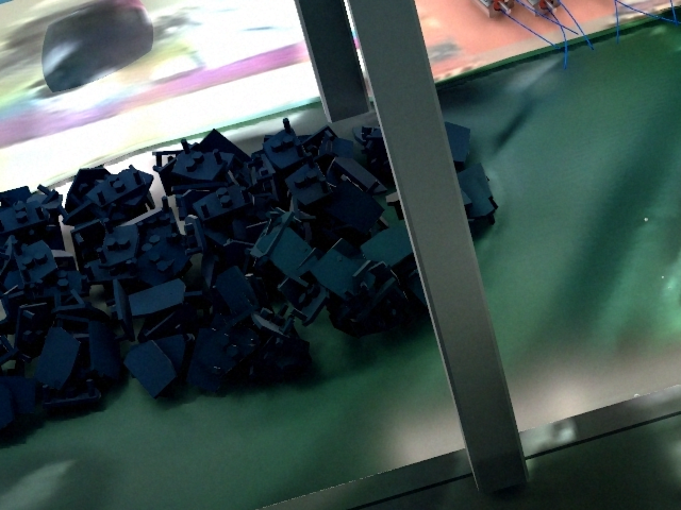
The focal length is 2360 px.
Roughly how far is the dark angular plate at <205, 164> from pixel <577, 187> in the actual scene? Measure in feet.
1 foot.
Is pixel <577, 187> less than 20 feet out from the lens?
Yes.
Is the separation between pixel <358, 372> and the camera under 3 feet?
No.
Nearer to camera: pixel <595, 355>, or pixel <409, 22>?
Pixel <409, 22>.
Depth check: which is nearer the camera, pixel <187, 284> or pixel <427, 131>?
Pixel <427, 131>.
